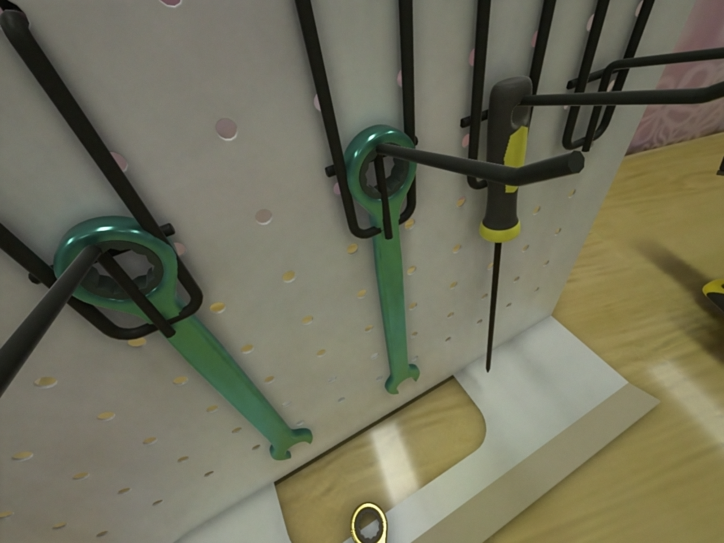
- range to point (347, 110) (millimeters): 87
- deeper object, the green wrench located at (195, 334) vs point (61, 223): green wrench located at (195, 334)
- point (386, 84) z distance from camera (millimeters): 88
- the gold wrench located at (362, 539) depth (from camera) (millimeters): 172
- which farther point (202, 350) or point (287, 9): point (202, 350)
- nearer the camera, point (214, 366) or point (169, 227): point (169, 227)
